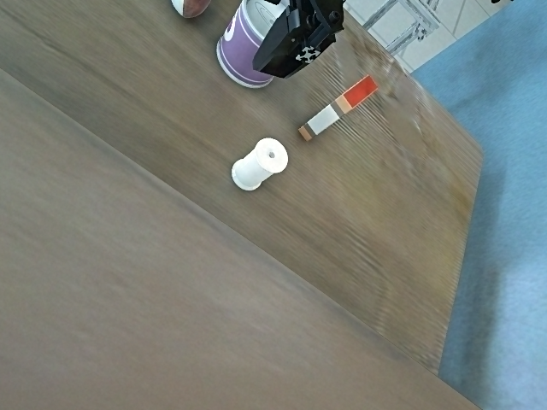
What distance separates the point at 294,216 from the camera? Give it in inches. Number only.

13.6

Estimate the depth separation of the point at 245,293 relative to the point at 29,389. Give it in inches. Number only.

1.8

Tell me the distance between the camera and the white spool at 259,169. Give it in inches. Number only.

11.5

